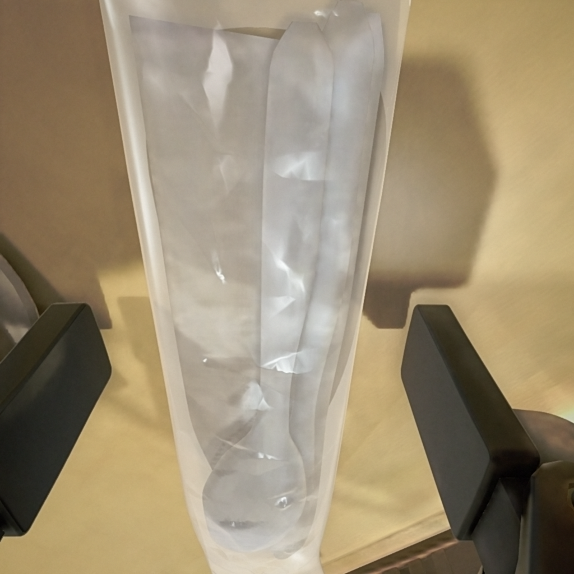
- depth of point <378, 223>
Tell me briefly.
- From where the picture was taken, point <378, 223> is about 84 mm away.
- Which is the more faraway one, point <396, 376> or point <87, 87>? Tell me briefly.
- From the camera's viewpoint, the farther of point <396, 376> and point <87, 87> is point <396, 376>.
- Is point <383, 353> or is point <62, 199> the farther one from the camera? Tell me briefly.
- Comparing point <62, 199> and point <383, 353>, the more distant object is point <383, 353>.
